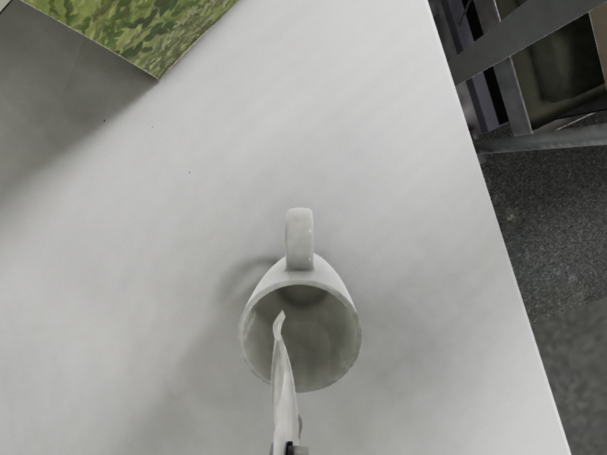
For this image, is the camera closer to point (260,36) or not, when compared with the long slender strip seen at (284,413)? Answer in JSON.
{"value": false}
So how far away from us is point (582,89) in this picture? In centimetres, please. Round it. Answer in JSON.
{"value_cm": 81}
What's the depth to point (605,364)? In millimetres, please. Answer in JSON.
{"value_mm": 1263}
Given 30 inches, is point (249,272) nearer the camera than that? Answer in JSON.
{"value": true}
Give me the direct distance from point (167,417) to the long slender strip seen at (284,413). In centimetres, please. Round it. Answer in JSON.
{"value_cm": 28}
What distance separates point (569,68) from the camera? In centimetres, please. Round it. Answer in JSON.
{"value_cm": 80}
